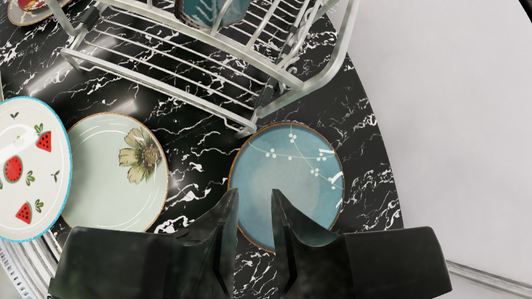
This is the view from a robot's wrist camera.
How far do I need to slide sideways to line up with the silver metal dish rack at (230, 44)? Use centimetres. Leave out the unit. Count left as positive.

+1.8

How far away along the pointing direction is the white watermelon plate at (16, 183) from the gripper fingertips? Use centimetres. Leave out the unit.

3.1

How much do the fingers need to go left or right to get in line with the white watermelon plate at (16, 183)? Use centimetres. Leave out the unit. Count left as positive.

+33.8

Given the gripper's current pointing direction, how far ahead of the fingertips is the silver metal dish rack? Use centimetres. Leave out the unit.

9.5

